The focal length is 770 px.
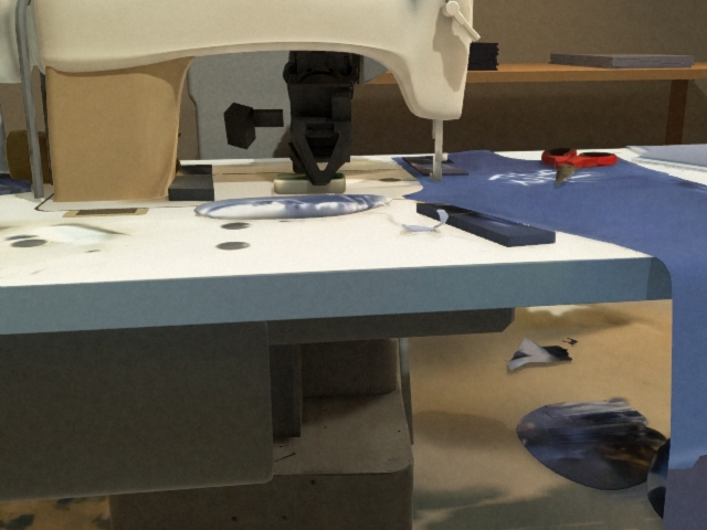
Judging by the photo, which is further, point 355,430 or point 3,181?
point 355,430

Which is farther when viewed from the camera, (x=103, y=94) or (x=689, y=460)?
(x=103, y=94)

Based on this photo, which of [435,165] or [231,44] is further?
[435,165]

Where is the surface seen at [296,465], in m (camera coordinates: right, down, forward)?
(-0.091, 0.322, 1.238)

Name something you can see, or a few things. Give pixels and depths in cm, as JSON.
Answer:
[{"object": "light blue panel", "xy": [668, 152], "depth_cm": 103.9}]

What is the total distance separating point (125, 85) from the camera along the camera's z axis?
2.472 feet

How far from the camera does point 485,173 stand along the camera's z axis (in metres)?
0.91

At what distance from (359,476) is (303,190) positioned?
58.7 cm

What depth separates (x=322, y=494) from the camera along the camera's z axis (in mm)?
1219

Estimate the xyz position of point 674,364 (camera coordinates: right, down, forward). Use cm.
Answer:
(23.9, 7.4, 57.3)

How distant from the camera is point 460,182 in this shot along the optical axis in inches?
33.52

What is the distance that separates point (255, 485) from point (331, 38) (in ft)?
2.43

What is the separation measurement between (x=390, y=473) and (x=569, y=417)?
791mm

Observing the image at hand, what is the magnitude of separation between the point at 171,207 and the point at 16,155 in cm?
23.7

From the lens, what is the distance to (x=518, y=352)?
227.1 centimetres

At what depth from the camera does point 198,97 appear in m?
1.15

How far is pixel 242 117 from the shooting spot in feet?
2.71

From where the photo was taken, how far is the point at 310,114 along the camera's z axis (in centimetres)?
83.7
